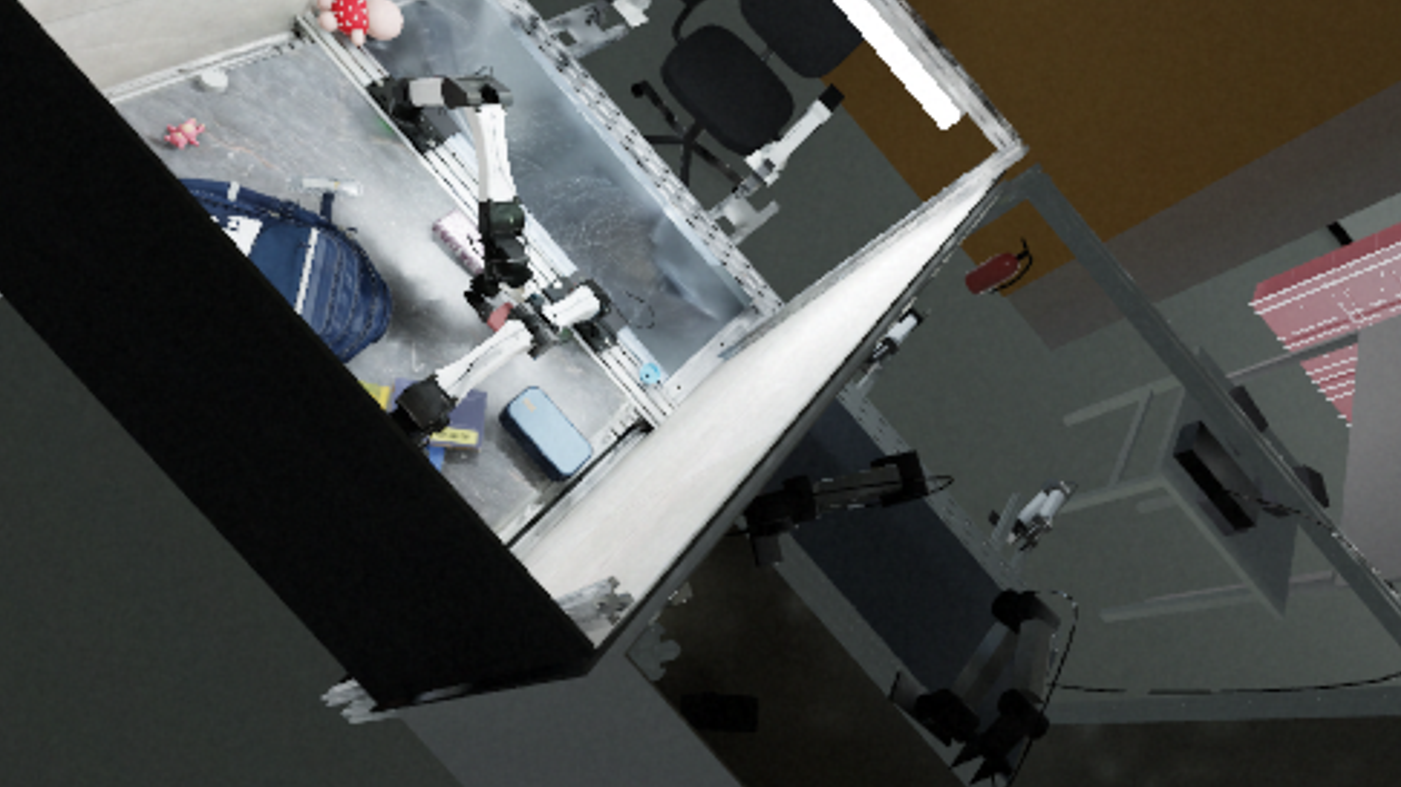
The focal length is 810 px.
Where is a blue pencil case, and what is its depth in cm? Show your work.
Pixel: (572, 451)
Edges: (513, 398), (577, 469)
Size in pixels = sqrt((577 - 513)^2 + (469 - 398)^2) = 96 px
Real size: about 19.9 cm
Depth = focal length * real size / size in pixels = 810 * 19.9 / 96 = 167.9 cm
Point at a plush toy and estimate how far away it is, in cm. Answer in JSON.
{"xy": [350, 7], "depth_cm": 182.6}
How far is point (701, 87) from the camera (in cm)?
288.2
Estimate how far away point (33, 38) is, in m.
0.680
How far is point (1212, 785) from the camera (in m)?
1.624
